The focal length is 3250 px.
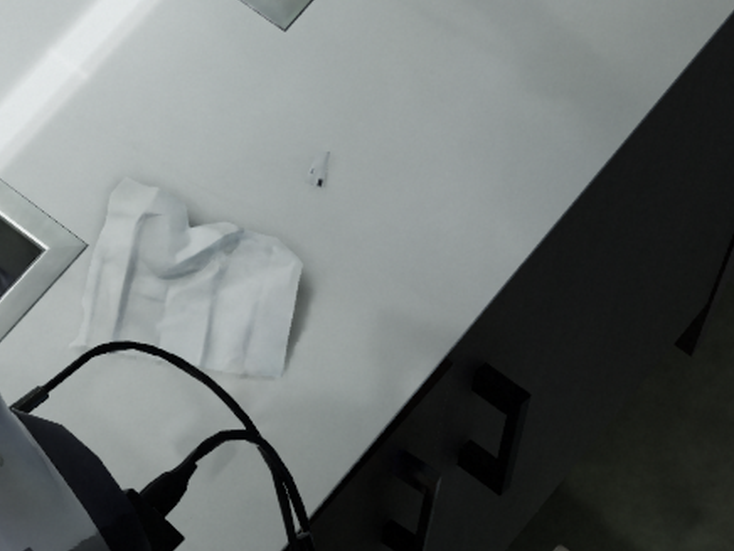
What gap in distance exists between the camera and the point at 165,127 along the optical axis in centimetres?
191.1

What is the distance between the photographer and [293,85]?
192.8 centimetres

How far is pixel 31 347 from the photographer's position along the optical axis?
1.846m

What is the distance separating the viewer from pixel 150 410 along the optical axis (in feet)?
6.019

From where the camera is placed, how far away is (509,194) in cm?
190.6

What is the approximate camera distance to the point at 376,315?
73.54 inches

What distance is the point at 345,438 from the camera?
6.019ft

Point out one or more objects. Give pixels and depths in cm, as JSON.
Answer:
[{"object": "white crumpled tissue", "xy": [154, 248], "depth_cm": 186.4}]
